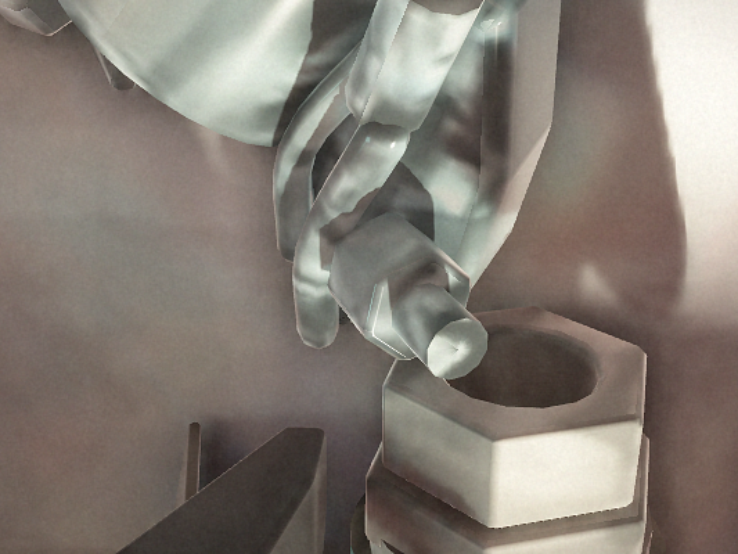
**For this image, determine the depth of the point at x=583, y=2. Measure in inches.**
4.1 in

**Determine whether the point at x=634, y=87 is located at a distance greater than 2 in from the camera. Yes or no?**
yes

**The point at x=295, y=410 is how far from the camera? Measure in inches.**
5.2 in

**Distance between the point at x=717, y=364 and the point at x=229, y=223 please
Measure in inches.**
2.3 in

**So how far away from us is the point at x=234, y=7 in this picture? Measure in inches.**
3.3 in

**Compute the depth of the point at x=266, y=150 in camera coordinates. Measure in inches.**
4.6 in

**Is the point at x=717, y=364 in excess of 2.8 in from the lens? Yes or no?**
yes

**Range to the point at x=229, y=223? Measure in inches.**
4.8 in

